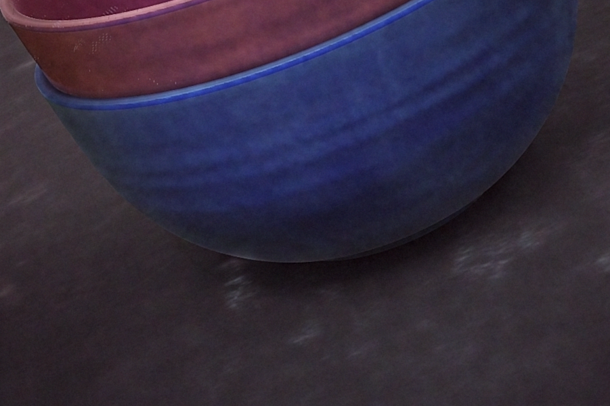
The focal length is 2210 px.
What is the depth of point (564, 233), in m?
0.55
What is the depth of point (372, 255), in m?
0.58
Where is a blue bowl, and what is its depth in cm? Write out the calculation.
Position in the image: (399, 145)
Endpoints: (115, 190), (576, 30)
Size in the image = √((576 − 115)² + (190 − 30)²) = 488 px
Physical size ≈ 12.3 cm
Depth = focal length × physical size / size in the image = 2210 × 12.3 / 488 = 55.7 cm
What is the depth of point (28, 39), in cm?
55.0
